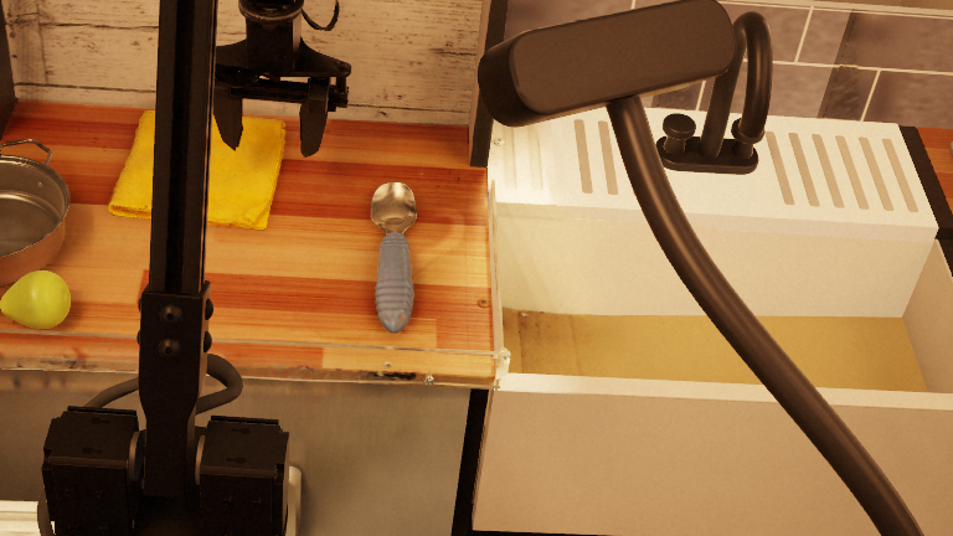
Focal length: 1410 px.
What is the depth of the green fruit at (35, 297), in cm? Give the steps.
Actual size: about 3.5 cm
Endpoints: (12, 286), (68, 313)
Size in pixels = sqrt((68 - 12)^2 + (313 - 286)^2) = 62 px
Distance from the camera = focal length * actual size / size in pixels = 1410 * 3.5 / 62 = 79.6 cm
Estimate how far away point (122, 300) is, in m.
0.861
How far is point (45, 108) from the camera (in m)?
0.992
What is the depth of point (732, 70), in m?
0.959
